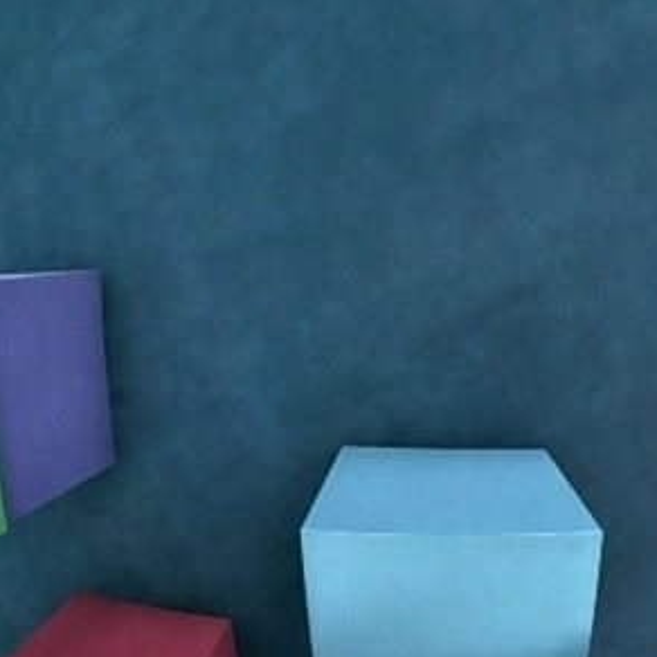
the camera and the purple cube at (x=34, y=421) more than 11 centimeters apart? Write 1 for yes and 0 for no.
1
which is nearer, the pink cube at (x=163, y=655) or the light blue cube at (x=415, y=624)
The light blue cube
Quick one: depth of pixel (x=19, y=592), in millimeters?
234 millimeters
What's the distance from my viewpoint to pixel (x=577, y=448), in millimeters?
185 millimeters
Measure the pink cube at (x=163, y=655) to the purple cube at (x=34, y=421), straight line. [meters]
0.095 meters
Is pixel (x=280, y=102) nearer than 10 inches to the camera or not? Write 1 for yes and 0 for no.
1
